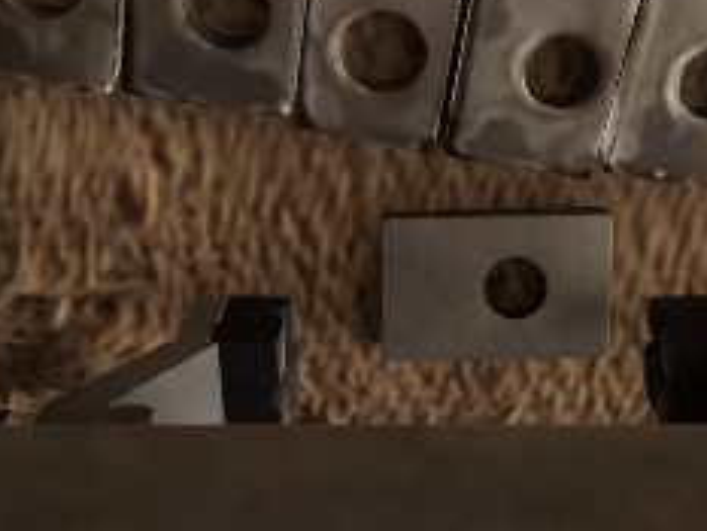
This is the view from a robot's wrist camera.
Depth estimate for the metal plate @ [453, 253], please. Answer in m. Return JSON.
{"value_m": 0.163}
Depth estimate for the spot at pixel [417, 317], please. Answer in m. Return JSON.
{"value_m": 0.167}
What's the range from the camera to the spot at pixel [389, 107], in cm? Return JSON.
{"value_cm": 15.3}
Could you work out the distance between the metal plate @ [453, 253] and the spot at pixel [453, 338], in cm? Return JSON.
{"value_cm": 1.5}
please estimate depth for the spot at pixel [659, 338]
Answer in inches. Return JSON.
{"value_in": 5.9}
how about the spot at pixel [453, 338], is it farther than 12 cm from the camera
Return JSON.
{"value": true}
